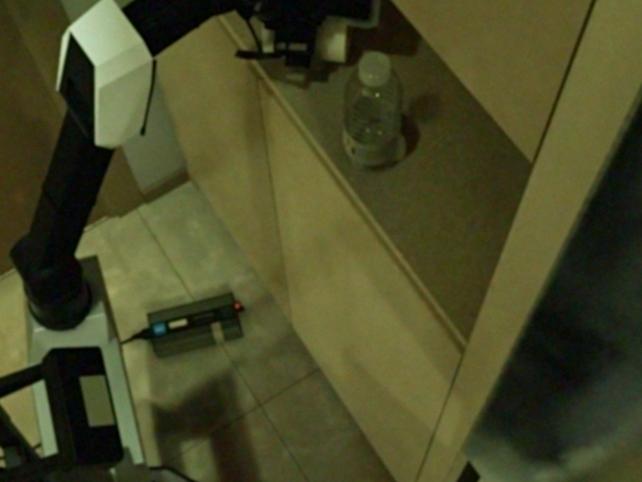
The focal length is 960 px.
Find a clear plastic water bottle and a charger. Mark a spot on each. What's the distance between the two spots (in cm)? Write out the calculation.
Clear plastic water bottle: pixel (367, 136), depth ≈ 106.4 cm
Charger: pixel (207, 316), depth ≈ 220.8 cm
Difference in the image plane ≈ 36.0 cm
Depth difference = 220.8 - 106.4 = 114.4 cm
Straight-line distance = sqrt(difference in the image plane^2 + depth difference^2) = sqrt(36.0^2 + 114.4^2) = 119.9 cm
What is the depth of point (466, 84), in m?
0.71
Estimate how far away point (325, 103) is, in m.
1.19
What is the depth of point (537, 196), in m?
0.71
